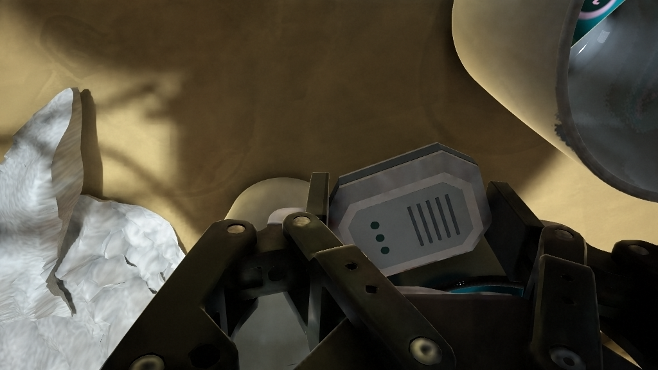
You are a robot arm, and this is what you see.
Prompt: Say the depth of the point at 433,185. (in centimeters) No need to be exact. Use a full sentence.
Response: The point at 433,185 has a depth from the camera of 15 centimeters.

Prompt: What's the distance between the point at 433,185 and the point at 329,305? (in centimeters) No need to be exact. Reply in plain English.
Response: Straight-line distance, the point at 433,185 to the point at 329,305: 6 centimeters.

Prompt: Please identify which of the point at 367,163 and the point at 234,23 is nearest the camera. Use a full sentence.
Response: Comparing how far the point at 367,163 and the point at 234,23 are from the camera, the nearer is the point at 234,23.

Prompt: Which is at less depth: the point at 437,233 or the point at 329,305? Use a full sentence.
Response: Of the point at 437,233 and the point at 329,305, nearest the camera position is the point at 329,305.

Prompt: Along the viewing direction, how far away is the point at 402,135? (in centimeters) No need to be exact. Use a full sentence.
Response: From the viewpoint of this photo, the point at 402,135 is 23 centimeters away.

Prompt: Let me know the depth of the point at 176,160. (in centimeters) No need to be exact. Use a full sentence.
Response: Relative to the camera, the point at 176,160 sits at a depth of 24 centimeters.

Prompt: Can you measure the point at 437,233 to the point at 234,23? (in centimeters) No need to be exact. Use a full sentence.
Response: The distance of the point at 437,233 from the point at 234,23 is about 14 centimeters.

